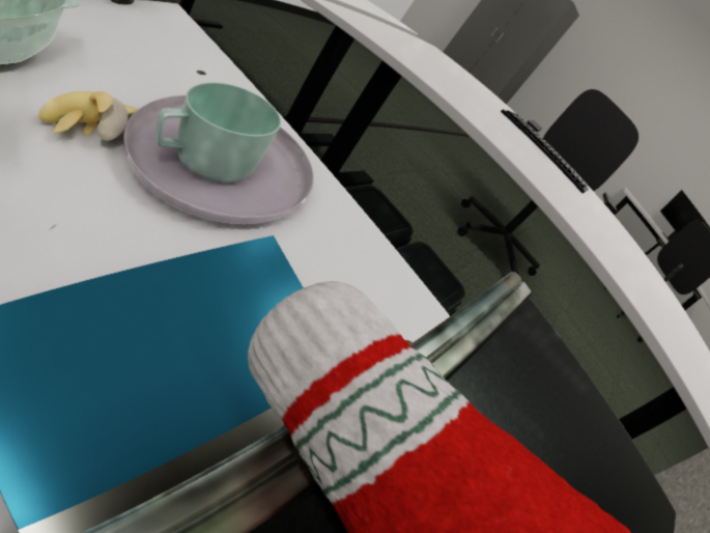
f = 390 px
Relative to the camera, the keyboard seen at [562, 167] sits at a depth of 102 centimetres.
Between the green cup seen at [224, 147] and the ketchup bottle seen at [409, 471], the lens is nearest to the ketchup bottle.
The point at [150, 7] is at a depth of 74 centimetres.
